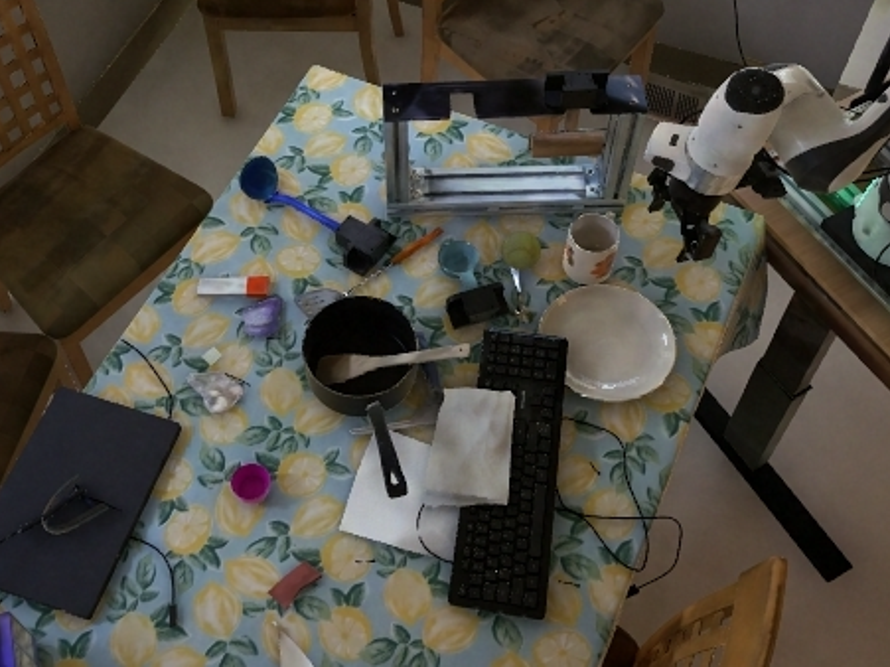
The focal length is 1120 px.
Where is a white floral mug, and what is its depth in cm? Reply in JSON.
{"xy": [596, 239], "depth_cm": 192.7}
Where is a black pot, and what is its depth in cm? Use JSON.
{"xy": [379, 334], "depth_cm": 188.0}
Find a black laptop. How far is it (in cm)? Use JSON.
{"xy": [81, 439], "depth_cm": 178.9}
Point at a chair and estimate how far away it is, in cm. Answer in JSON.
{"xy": [243, 10], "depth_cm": 283.9}
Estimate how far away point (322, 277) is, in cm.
196.0
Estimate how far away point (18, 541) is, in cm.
169.6
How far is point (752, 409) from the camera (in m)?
2.329
